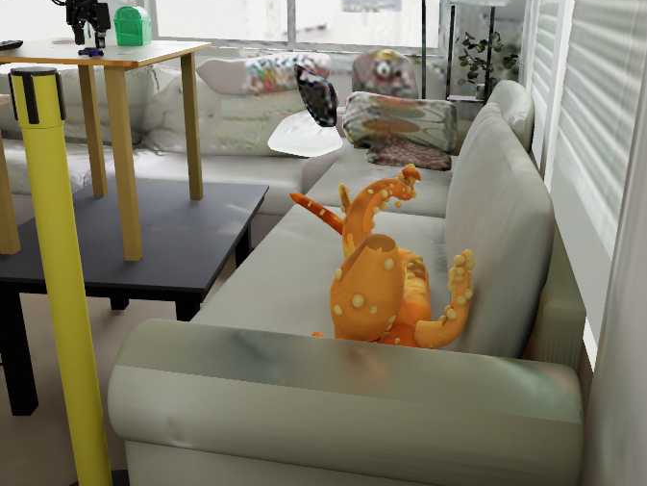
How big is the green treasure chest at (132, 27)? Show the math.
True size ≈ 11.0 cm
Endpoints: (132, 6), (132, 46)
Size in the image = 46 − 6 = 40 px
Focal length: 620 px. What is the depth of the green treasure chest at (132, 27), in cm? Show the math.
Depth = focal length × true size / size in the image = 620 × 11.0 / 40 = 170.5 cm
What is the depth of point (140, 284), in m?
1.496
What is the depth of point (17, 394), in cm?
172.5
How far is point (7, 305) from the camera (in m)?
1.634
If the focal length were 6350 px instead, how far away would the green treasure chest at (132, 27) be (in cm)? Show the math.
Depth = focal length × true size / size in the image = 6350 × 11.0 / 40 = 1746.2 cm
